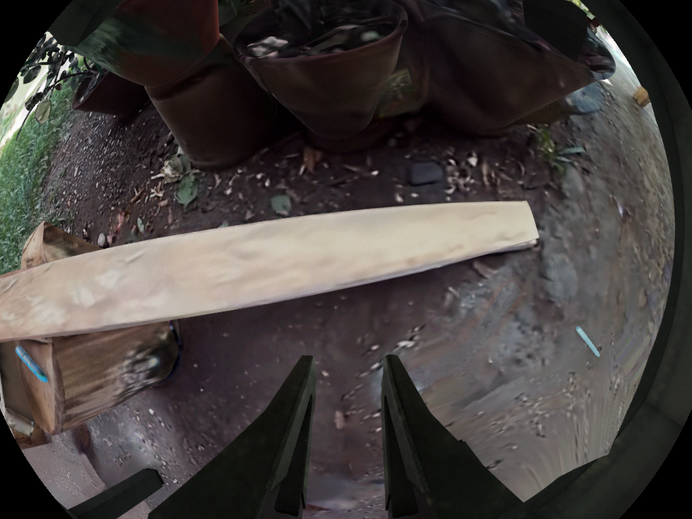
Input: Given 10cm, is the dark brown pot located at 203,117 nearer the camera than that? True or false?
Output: False
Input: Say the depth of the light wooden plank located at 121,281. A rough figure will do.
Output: 16cm
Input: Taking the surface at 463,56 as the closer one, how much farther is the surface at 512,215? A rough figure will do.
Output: 12cm
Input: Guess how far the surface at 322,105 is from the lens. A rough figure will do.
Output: 27cm
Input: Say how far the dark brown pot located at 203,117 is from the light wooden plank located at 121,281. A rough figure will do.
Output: 26cm
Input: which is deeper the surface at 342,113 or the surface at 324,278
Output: The surface at 342,113
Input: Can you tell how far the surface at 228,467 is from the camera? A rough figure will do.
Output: 4cm
